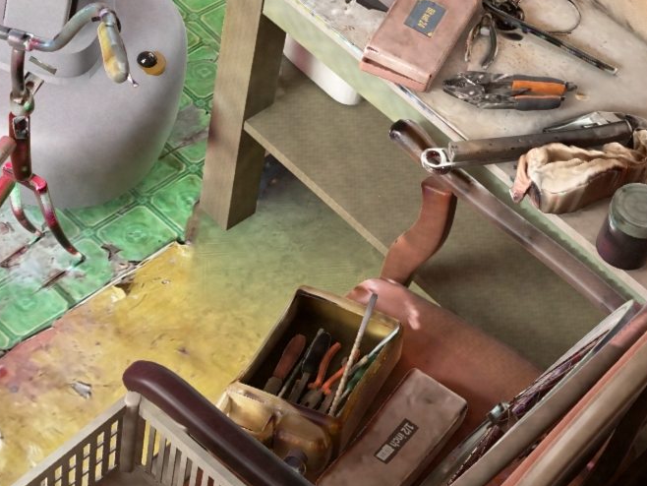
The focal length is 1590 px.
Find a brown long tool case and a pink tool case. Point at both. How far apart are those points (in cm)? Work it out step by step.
Brown long tool case: pixel (425, 420), depth ≈ 242.9 cm
Pink tool case: pixel (403, 36), depth ≈ 255.8 cm
Offset across the image ≈ 60.6 cm
Depth offset = 255.8 - 242.9 = 12.9 cm
Total distance = sqrt(offset across the image^2 + depth offset^2) = sqrt(60.6^2 + 12.9^2) = 62.0 cm
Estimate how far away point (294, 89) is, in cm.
306.8
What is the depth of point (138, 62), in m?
3.138
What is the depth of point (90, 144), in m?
3.033
